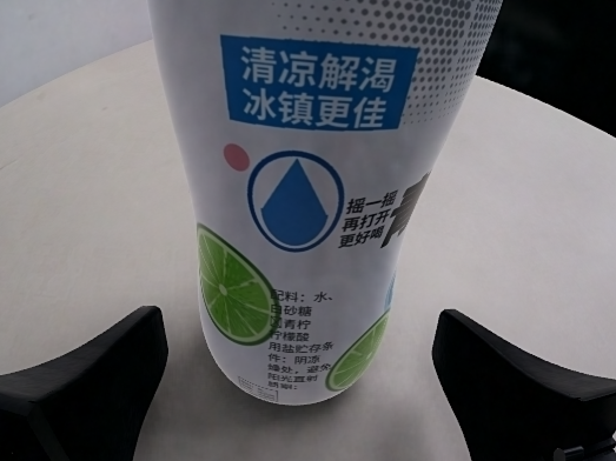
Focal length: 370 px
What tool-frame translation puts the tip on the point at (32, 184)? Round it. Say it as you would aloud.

left nineteen centimetres, up four centimetres and forward eleven centimetres

